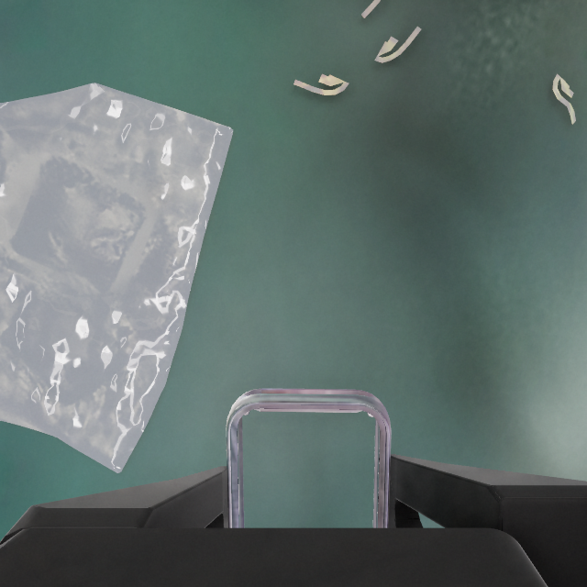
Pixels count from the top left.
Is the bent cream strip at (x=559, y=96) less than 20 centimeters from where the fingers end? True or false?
True
